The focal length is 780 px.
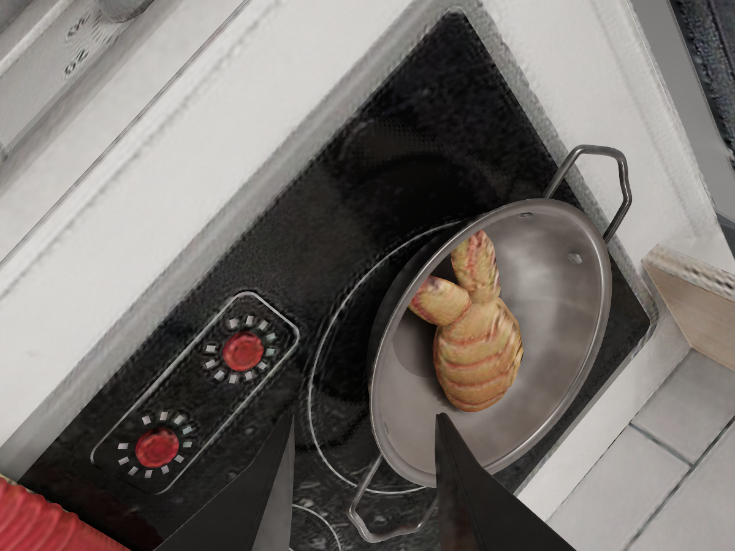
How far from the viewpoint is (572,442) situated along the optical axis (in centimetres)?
34.7

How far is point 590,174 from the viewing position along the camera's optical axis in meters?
0.29

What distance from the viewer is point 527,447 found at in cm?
27.5

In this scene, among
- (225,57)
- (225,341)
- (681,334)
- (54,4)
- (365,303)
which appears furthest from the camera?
(681,334)

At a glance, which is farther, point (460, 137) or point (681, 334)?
point (681, 334)

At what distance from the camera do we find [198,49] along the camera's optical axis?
6.32 inches

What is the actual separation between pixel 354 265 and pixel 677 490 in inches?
7.62

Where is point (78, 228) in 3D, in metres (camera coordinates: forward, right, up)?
(0.195, -0.072, 0.012)

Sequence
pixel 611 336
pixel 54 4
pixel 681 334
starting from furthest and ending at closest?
1. pixel 681 334
2. pixel 611 336
3. pixel 54 4

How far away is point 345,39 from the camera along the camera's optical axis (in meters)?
0.21

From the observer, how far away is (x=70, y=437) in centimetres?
21.1

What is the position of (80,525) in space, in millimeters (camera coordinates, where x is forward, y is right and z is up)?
(205, -75, -66)

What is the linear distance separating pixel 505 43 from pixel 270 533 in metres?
0.16

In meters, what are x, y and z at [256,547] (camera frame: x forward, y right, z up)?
(0.150, -0.021, -0.052)

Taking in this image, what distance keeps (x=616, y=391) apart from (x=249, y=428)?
7.24 inches

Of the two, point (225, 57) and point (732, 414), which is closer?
point (225, 57)

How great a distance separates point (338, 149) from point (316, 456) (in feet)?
0.34

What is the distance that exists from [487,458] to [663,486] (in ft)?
0.38

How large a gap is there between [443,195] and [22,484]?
0.483ft

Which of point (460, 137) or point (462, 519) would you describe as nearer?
point (462, 519)

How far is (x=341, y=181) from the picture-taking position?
226mm

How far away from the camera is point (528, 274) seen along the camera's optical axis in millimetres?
275

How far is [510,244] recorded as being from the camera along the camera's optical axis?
26.5cm
